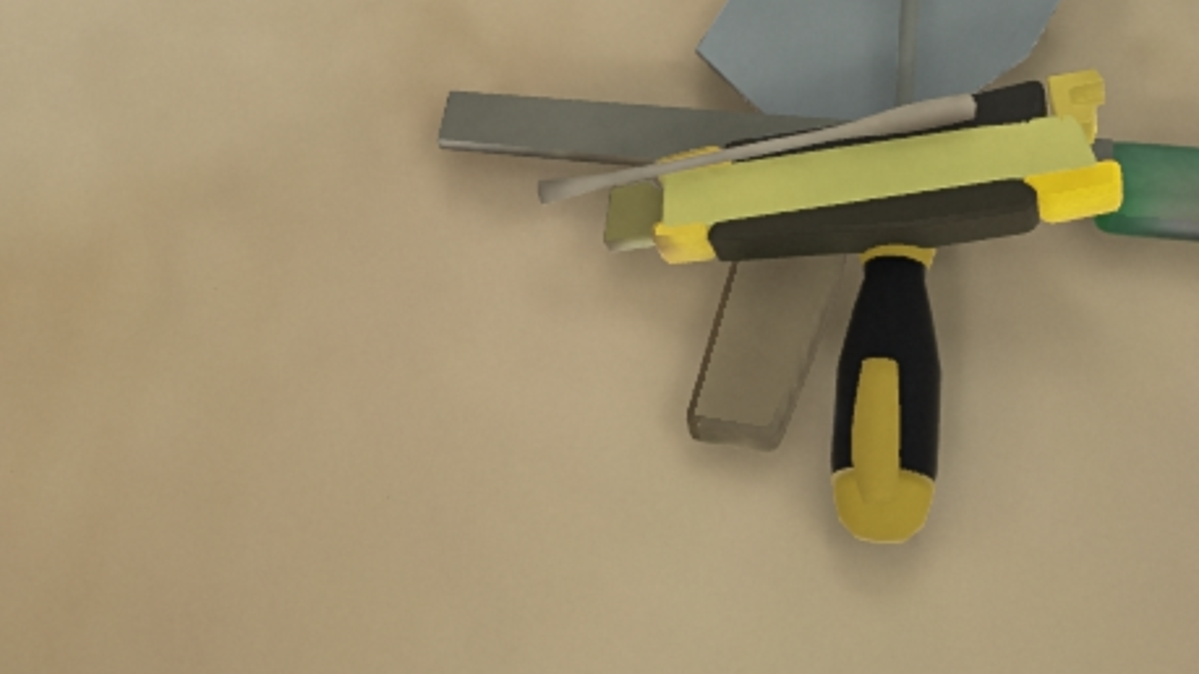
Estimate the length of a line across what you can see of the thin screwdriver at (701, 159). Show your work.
Real span ≈ 12.3 cm
Opposite edges: (538, 192), (976, 104)
Span in the image = √((976 - 538)² + (192 - 104)²) = 447 px
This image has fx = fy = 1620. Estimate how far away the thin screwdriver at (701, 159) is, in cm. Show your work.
Depth = focal length × real span / span in the image = 1620 × 12.3 / 447 = 44.6 cm
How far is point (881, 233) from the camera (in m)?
0.432
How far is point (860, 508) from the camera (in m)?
0.404
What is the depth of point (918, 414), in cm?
41.3
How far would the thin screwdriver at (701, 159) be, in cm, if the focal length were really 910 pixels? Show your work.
Depth = focal length × real span / span in the image = 910 × 12.3 / 447 = 25.0 cm
